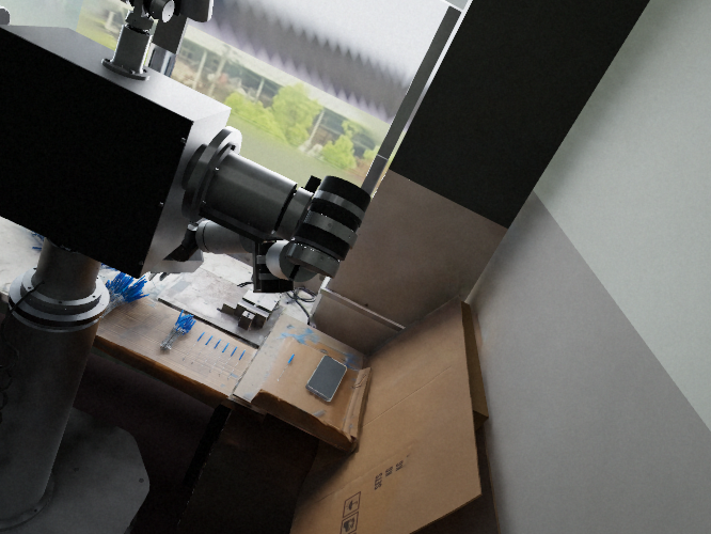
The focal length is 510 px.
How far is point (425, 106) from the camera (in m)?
1.456
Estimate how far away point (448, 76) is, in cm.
142.2
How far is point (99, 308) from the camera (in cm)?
99.0
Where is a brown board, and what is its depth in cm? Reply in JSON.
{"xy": [140, 326], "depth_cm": 129.4}
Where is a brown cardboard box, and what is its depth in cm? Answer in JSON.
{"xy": [401, 409], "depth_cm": 123.5}
